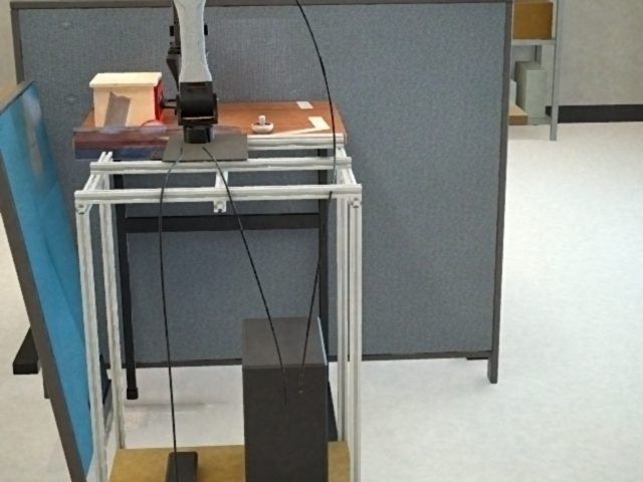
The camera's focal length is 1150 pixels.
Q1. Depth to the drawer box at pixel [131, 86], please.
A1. 258 cm

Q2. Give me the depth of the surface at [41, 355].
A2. 253 cm

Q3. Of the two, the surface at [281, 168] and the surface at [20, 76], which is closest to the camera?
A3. the surface at [281, 168]

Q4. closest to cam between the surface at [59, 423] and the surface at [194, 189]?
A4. the surface at [194, 189]

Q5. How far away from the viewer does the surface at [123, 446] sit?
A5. 247 cm

